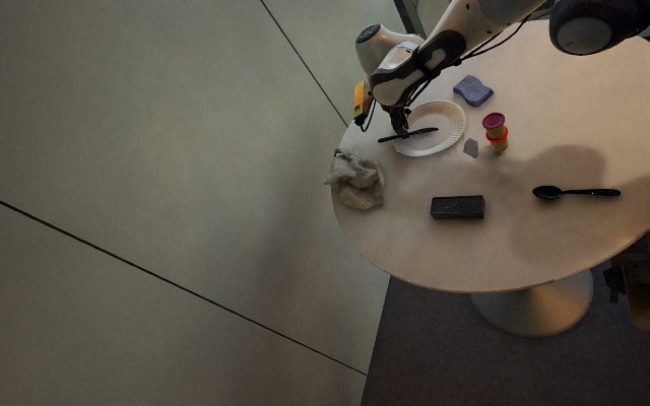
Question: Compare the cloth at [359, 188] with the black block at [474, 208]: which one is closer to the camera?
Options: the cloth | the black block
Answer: the black block

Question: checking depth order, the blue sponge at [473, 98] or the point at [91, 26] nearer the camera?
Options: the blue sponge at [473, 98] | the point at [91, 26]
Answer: the point at [91, 26]

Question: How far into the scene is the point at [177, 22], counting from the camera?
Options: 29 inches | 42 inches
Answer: 42 inches

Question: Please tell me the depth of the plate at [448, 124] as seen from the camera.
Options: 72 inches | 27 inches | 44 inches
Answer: 44 inches

